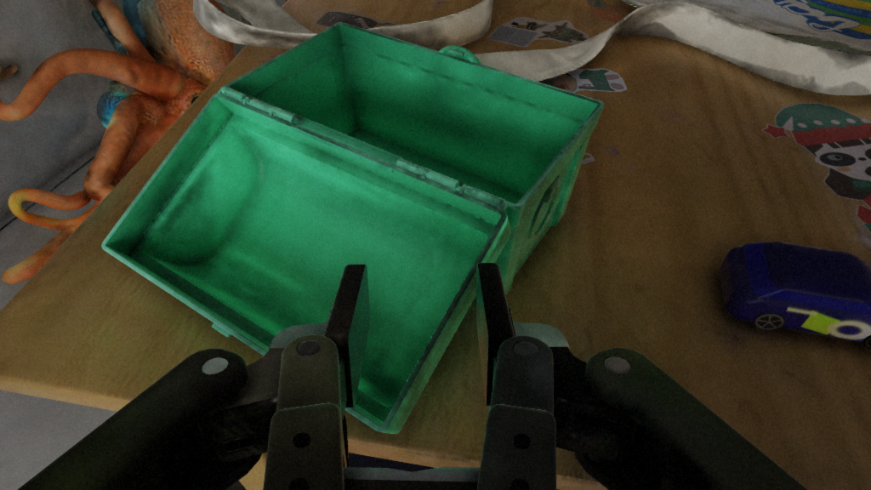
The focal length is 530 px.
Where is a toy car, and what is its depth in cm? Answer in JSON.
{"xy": [804, 282], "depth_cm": 19.5}
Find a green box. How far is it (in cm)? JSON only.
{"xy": [417, 175], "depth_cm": 17.8}
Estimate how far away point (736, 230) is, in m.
0.247
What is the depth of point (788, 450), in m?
0.175
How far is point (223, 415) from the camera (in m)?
0.107
